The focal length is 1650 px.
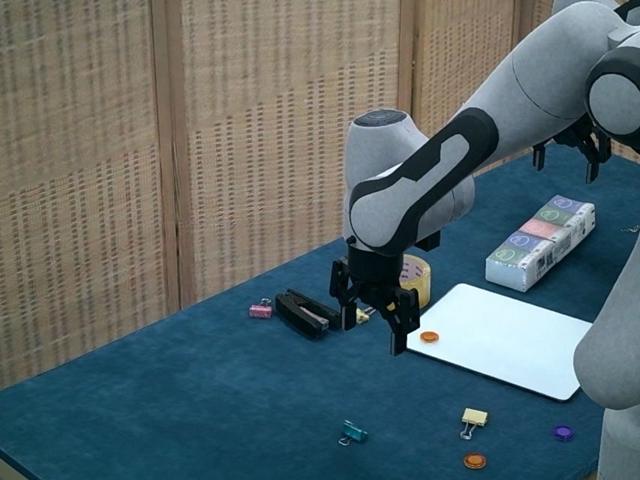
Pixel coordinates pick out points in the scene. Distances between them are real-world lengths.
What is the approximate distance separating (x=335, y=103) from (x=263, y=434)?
1.07m

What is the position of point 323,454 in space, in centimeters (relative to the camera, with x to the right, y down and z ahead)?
(0.5, 29.8, 228.6)

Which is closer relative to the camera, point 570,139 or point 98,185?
point 570,139

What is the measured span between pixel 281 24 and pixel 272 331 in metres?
0.78

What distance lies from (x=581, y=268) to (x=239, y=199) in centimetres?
80.3

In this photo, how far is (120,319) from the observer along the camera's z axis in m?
3.24

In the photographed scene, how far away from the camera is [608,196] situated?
2979 millimetres

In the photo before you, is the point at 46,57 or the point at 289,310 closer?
the point at 289,310

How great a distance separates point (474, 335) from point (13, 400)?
2.320ft

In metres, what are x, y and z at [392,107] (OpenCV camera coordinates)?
(0.144, -0.264, 3.281)

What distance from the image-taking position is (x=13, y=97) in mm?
2874

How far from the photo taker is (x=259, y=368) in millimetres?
2477

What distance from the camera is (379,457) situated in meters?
2.28

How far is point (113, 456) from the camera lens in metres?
2.28

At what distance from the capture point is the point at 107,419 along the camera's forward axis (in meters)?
2.36

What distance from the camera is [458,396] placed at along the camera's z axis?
2.41 m

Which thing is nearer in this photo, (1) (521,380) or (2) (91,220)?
(1) (521,380)
